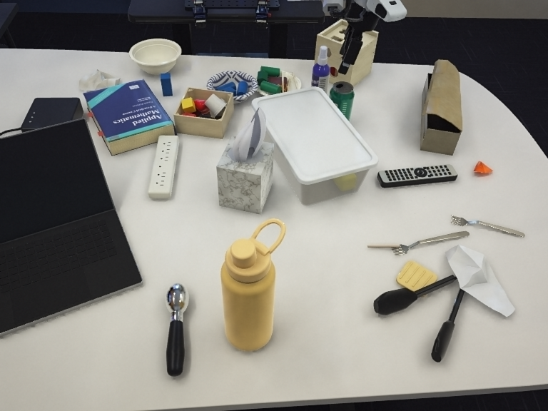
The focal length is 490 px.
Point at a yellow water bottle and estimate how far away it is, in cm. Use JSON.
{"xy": [240, 289], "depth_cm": 76.2}
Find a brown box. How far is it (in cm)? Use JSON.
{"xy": [438, 118], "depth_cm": 133.0}
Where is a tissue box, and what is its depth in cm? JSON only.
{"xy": [242, 183], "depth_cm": 107.7}
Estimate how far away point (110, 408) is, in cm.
82.5
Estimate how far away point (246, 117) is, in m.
1.39
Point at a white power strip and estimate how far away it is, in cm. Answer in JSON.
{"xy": [167, 149], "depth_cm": 124.8}
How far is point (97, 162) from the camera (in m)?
1.09
